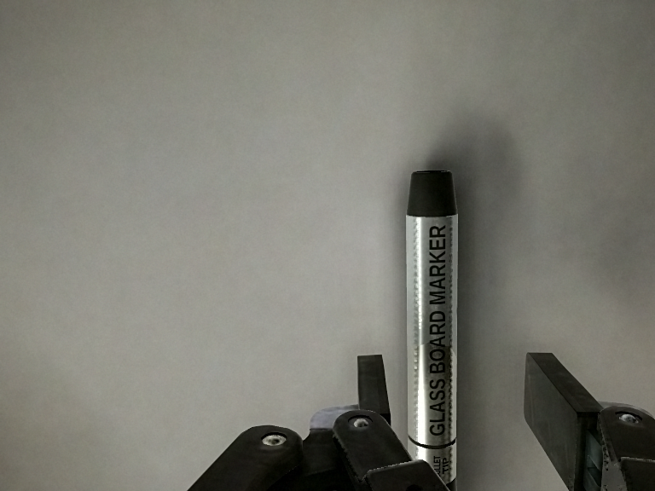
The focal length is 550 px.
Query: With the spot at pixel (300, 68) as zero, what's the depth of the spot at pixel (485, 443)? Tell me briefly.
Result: The gap is 3 cm.
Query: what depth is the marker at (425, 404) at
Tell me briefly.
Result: About 17 cm from the camera.
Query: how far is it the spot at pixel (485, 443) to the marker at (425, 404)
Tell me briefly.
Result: Roughly 4 cm.
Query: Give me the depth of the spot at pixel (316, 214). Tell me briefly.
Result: Looks like 17 cm.
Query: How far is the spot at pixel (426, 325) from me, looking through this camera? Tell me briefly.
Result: Close to 16 cm.
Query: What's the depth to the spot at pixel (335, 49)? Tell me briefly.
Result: Depth: 16 cm.
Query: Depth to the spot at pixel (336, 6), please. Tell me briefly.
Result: Its depth is about 16 cm.
